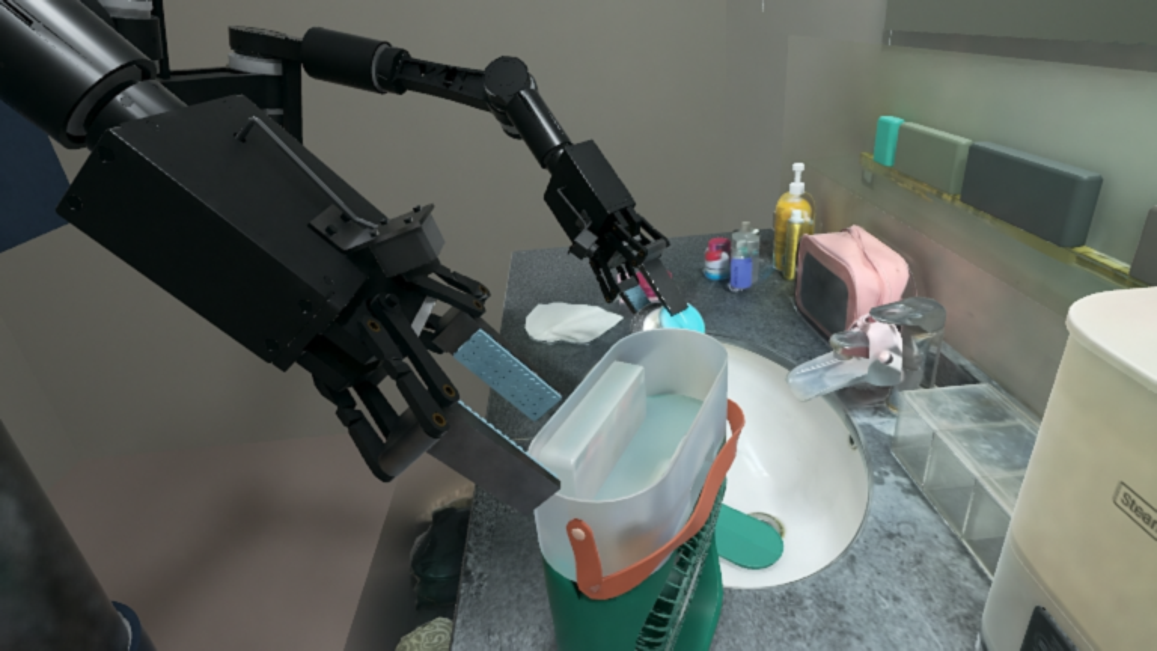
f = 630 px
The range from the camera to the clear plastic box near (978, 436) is 62.0 centimetres.
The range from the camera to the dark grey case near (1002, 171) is 66.1 centimetres.
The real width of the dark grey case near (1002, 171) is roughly 6.9 centimetres.
